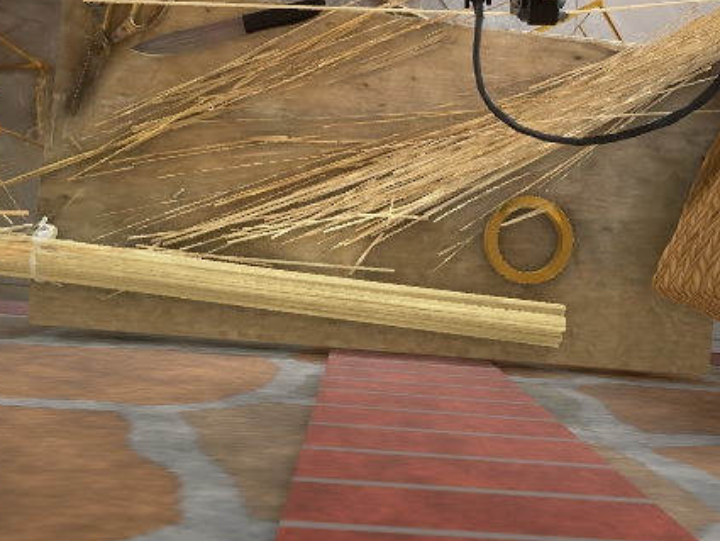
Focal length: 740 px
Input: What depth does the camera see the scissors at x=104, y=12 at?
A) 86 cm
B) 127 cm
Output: A)
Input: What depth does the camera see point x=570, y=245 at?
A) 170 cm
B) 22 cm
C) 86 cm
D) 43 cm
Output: C)
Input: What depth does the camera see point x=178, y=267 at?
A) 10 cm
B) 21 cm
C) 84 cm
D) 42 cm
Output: C)
